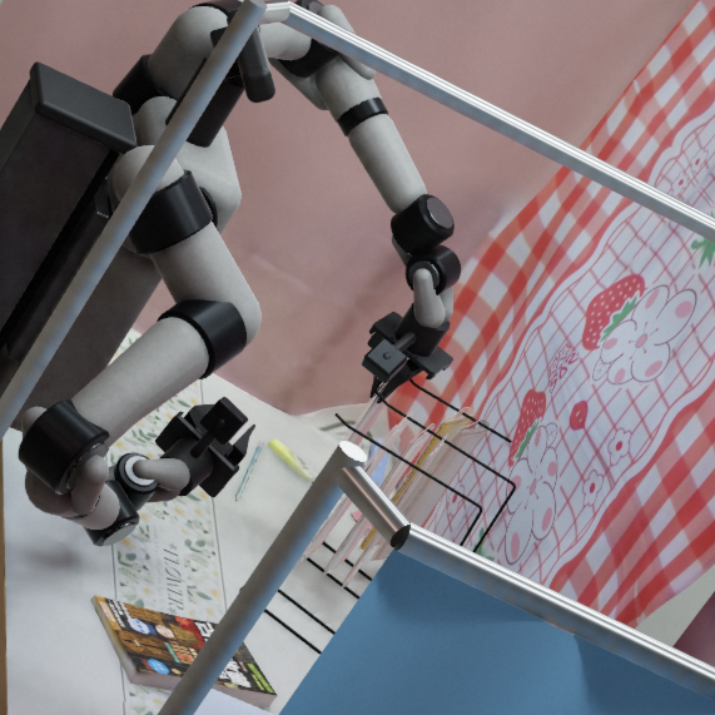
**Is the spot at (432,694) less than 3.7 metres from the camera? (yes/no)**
yes

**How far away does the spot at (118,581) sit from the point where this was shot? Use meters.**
3.61

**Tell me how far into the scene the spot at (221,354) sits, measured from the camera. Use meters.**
3.34

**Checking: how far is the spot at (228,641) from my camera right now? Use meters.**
2.09

